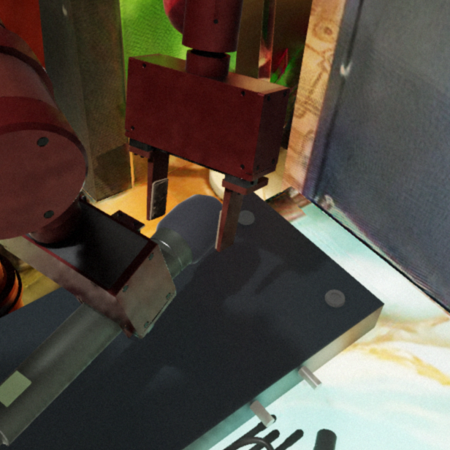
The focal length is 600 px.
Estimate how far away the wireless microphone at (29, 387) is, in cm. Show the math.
Physical size ≈ 3.7 cm
Edge pixels: (13, 371), (48, 405)
Size in the image = √((48 - 13)² + (405 - 371)²) = 49 px
Depth = focal length × physical size / size in the image = 600 × 3.7 / 49 = 45.3 cm
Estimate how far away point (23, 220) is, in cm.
24.0
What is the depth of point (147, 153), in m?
0.552
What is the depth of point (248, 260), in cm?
67.5
